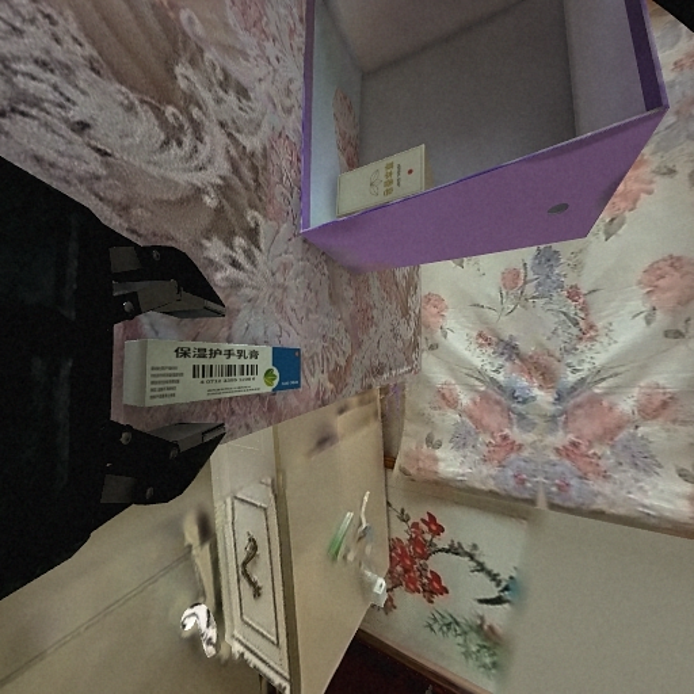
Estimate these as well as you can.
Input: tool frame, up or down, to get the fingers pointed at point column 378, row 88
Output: up
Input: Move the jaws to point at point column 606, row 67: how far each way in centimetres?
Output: 27.1 cm right; 22.4 cm up
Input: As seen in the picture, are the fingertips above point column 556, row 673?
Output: yes
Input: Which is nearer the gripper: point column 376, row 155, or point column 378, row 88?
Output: point column 376, row 155
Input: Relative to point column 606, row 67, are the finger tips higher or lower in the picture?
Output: lower
